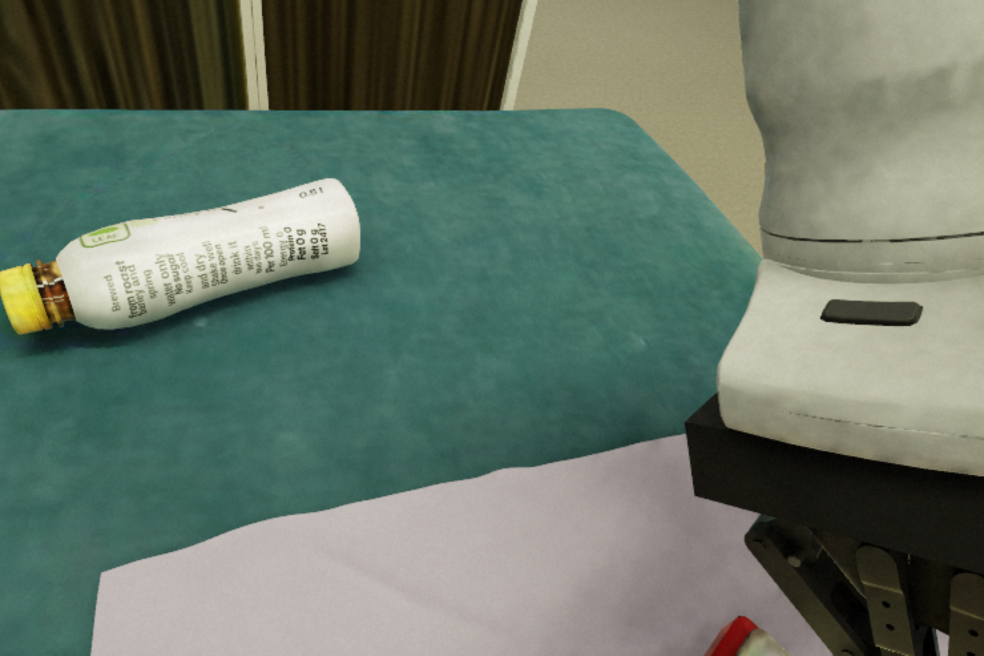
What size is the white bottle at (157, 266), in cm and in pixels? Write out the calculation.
True span ≈ 19.8 cm
Opposite edges: (40, 296), (357, 216)
Span in pixels = √((357 − 40)² + (296 − 216)²) = 327 px
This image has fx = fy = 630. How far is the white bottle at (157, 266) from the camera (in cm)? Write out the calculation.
Distance from the camera = focal length × true span / span in pixels = 630 × 19.8 / 327 = 38.1 cm
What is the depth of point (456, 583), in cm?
32.1
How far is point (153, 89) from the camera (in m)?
0.901
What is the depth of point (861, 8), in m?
0.160
